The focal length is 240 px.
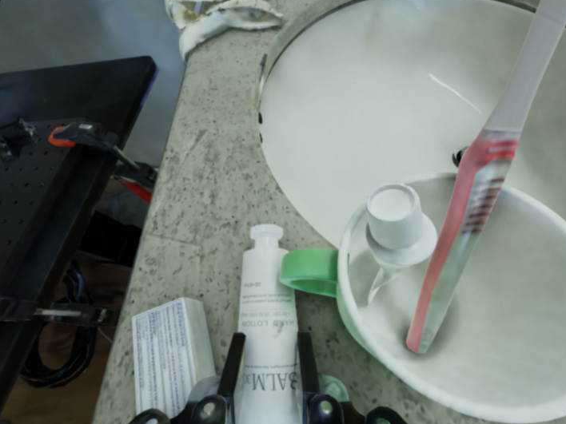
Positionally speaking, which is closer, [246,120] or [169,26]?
[246,120]

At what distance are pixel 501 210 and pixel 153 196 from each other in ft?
0.808

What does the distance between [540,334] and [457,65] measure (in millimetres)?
437

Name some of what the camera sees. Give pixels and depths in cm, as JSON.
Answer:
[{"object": "small white tube", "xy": [423, 247], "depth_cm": 8.0}, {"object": "patterned cloth", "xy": [229, 15], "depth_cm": 30.8}]

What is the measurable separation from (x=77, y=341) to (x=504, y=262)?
53.5cm

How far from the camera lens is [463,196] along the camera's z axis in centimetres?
8.3

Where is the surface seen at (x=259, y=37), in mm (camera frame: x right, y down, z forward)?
(-31, -227, 306)

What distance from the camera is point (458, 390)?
74mm

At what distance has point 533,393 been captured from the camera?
66mm

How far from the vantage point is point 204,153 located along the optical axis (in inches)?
9.17

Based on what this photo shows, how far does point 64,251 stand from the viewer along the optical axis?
269 millimetres

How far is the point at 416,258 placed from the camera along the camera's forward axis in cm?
7.9

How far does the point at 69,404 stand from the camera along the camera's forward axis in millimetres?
928

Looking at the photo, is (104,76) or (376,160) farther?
(104,76)

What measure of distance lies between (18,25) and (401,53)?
3.637 feet

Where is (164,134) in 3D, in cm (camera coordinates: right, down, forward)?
(-57.5, -37.6, 114.1)

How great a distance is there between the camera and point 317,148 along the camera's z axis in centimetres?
35.5

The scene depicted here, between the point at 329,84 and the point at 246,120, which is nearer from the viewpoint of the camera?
the point at 246,120
